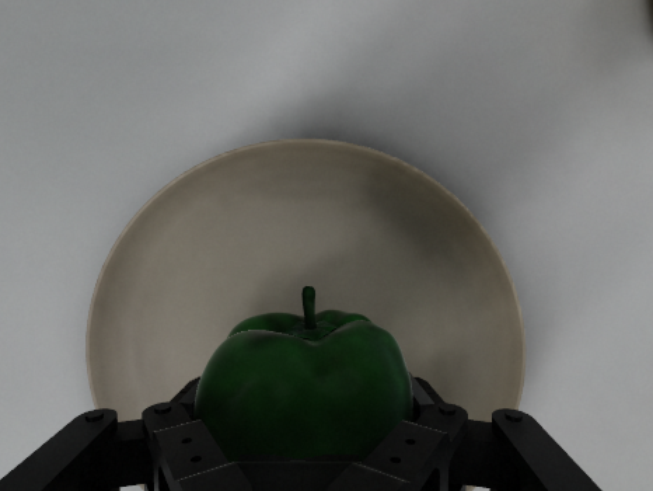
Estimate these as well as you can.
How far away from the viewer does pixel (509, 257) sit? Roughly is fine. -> 24 centimeters
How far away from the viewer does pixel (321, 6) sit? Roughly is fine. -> 23 centimeters
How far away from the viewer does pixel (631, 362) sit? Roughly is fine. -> 25 centimeters
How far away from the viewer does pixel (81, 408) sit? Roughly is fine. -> 26 centimeters
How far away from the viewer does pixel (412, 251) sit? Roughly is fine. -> 24 centimeters
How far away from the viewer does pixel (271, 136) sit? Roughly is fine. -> 24 centimeters
